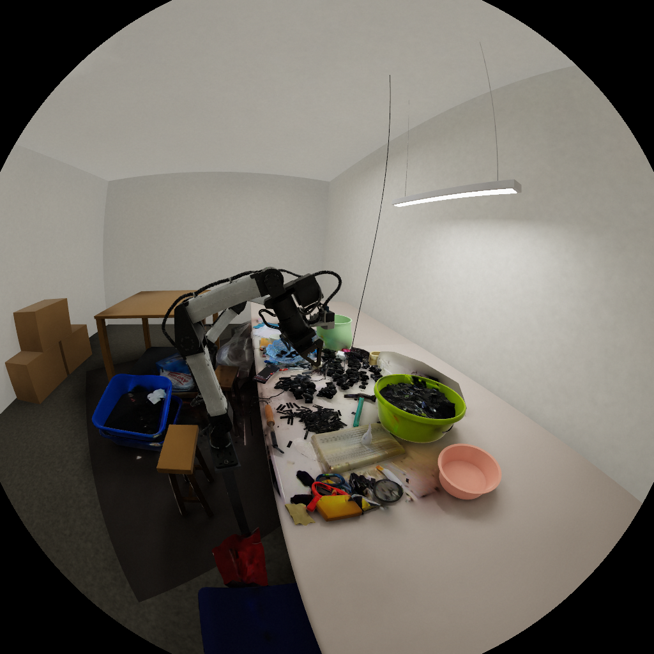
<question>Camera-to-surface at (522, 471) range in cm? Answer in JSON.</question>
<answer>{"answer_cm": 59.1}</answer>
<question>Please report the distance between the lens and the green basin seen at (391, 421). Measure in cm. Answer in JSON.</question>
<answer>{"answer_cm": 79.6}</answer>
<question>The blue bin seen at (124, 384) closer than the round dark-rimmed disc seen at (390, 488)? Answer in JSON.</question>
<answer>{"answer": false}</answer>
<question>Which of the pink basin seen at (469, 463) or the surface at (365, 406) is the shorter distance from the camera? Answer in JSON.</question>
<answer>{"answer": "pink basin seen at (469, 463)"}</answer>
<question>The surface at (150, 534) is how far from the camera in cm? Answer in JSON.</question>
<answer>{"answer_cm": 71.5}</answer>
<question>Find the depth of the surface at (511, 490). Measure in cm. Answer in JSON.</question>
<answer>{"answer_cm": 52.6}</answer>
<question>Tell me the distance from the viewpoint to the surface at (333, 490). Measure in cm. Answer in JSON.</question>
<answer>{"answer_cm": 56.4}</answer>
